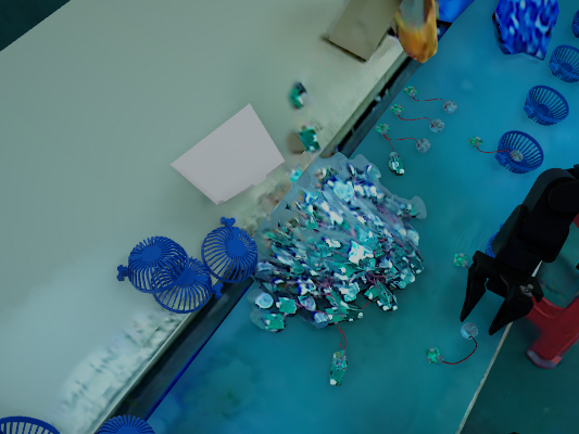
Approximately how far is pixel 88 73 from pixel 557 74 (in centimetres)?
93.5

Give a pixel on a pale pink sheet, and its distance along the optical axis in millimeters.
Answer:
(249, 164), 1191 millimeters

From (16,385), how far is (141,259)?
8.72 inches

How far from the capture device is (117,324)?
1.006 metres

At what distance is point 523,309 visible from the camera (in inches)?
40.30

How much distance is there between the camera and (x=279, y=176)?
1203 mm

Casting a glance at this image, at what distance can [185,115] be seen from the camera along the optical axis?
1216 millimetres

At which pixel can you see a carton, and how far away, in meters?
(353,35), 1.370 meters

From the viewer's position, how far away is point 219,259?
1.102 m

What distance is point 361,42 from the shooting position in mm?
1364

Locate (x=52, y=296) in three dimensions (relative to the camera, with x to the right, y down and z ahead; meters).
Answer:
(-0.315, 0.106, 1.003)

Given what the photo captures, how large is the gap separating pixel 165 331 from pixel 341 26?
0.665m

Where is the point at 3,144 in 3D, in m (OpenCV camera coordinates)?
(-0.418, -0.106, 1.102)

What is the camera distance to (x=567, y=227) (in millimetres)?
1053

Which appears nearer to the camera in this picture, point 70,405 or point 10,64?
point 70,405

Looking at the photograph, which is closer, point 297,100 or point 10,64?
point 10,64

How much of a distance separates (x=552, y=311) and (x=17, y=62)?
144.1cm

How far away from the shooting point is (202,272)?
3.413 feet

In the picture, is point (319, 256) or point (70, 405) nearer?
point (70, 405)
